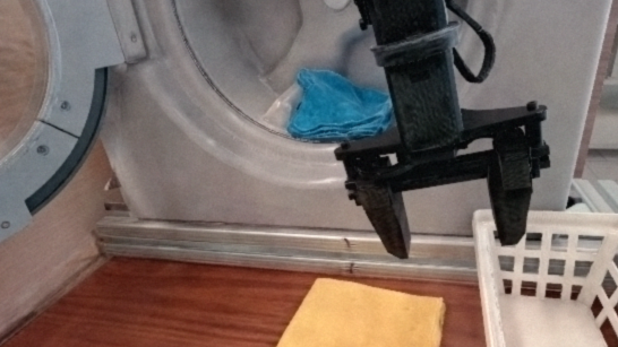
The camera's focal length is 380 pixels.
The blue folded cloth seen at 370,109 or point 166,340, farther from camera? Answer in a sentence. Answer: The blue folded cloth seen at 370,109 is further away.
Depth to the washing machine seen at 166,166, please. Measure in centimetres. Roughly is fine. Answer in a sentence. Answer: The washing machine seen at 166,166 sits about 34 cm away.
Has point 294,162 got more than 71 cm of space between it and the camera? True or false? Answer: false
